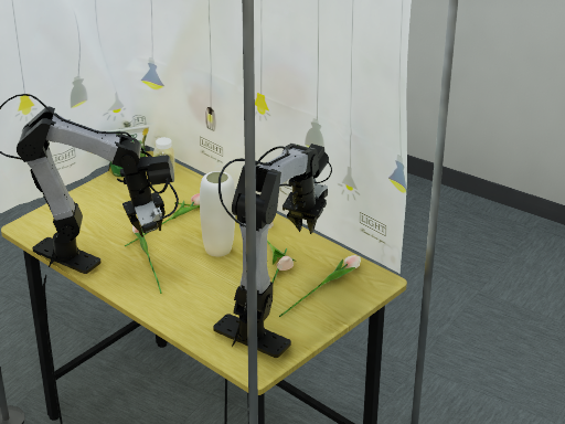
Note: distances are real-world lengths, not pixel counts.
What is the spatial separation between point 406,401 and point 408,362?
0.19m

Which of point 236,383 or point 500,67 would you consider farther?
point 500,67

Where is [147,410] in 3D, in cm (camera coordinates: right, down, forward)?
(-44.0, 64.5, 379.0)

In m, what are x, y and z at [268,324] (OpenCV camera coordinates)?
(-0.036, 0.288, 2.996)

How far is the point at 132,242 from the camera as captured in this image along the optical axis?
3288 mm

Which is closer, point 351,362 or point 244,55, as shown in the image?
point 244,55

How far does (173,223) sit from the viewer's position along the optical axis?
3374 mm

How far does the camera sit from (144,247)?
3.25 metres

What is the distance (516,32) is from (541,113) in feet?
1.10

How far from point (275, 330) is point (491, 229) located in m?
1.91

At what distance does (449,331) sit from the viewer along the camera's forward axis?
4.13m

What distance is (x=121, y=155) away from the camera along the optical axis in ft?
9.85

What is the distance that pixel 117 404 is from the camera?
3811 millimetres

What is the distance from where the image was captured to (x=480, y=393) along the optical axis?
12.670 ft

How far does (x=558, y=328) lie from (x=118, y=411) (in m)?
1.58

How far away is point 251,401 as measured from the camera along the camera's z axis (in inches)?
106.43
